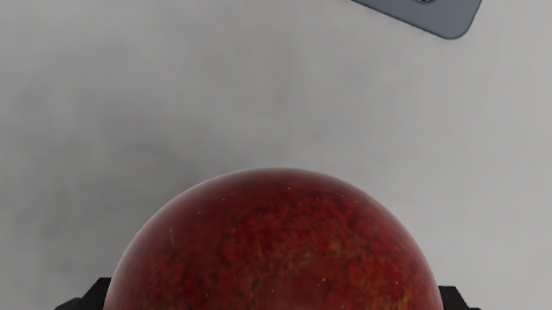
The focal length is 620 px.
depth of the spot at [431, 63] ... 215 millimetres.
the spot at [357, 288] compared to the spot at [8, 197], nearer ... The spot at [357, 288].
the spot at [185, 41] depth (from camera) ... 212 millimetres.
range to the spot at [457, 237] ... 232 millimetres.
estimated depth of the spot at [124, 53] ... 214 millimetres.
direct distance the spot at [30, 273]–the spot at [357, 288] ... 171 millimetres.
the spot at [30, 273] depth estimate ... 235 millimetres.
